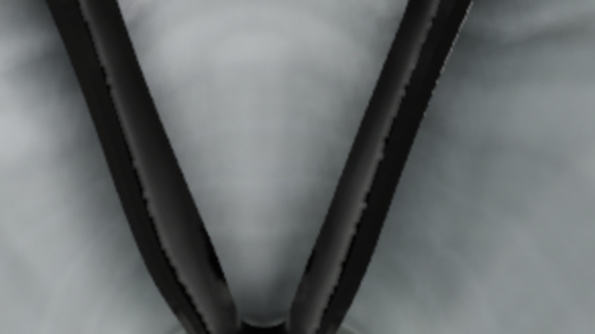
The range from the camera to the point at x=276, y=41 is 68 mm.
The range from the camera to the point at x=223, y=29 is 66 mm.
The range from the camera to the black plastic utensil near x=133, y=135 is 57 mm.
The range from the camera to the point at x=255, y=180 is 83 mm.
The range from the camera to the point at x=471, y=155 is 67 mm.
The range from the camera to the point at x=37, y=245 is 58 mm.
